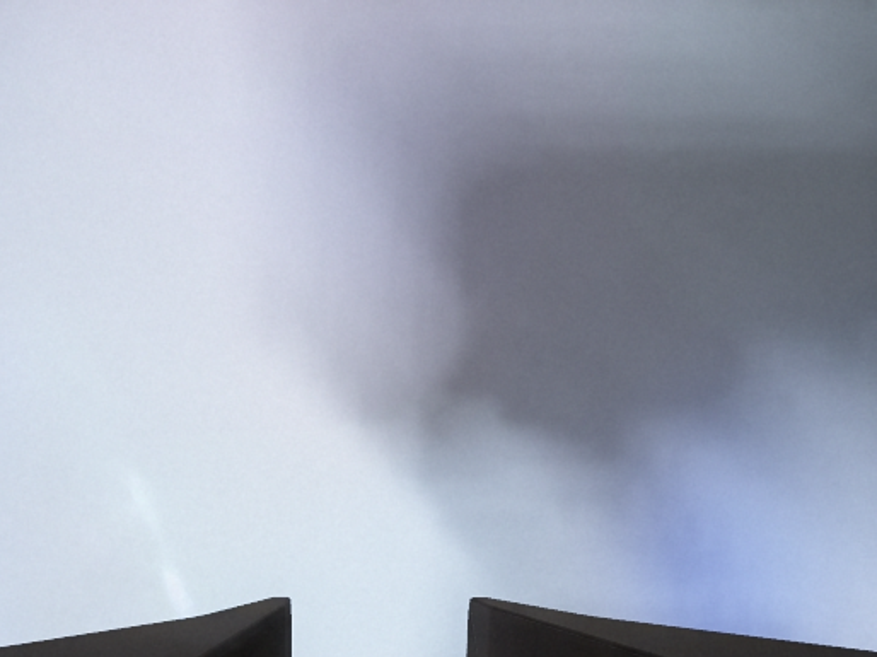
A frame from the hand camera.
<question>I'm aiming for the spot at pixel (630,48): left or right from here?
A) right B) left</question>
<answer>A</answer>
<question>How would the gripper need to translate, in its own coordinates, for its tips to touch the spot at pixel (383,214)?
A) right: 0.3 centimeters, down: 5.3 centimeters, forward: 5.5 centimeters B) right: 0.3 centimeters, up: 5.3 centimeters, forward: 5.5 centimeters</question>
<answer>B</answer>
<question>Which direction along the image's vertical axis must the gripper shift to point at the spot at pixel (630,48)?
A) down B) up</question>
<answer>B</answer>
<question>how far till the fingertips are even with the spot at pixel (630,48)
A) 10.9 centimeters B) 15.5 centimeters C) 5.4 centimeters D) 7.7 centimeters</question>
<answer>C</answer>
